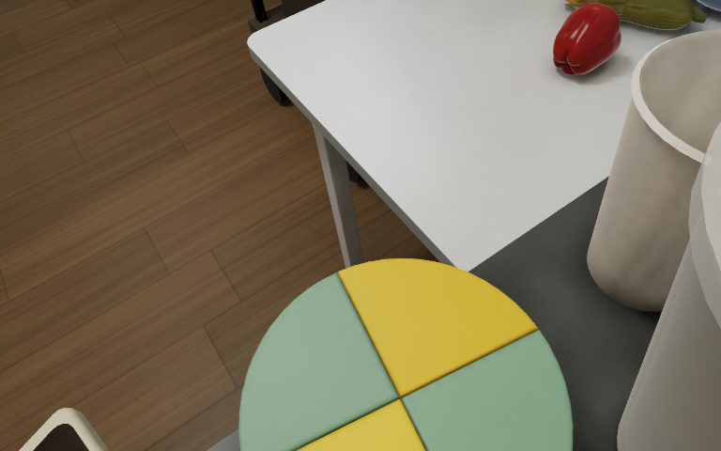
Find the depth of the spot at (0,358). I need it in metres. Tell me briefly. I'd say 1.366m.
Please give distance of the green yellow disc seen at (343,377) from the spot at (407,168). I need it in metres. Tell me briefly. ~0.507m
I want to know how far the spot at (401,334) is from the red bell pepper seen at (589,36). I need it in metres. Tell me briefly. I get 0.635m.
Let me know the depth of the red bell pepper seen at (589,36). I need it in metres. Tell me briefly. The red bell pepper seen at (589,36) sits about 0.643m away.
Give the range difference of the spot at (233,334) relative to the spot at (401,334). I need it in metres. Tell me briefly. The spot at (233,334) is farther by 1.204m.
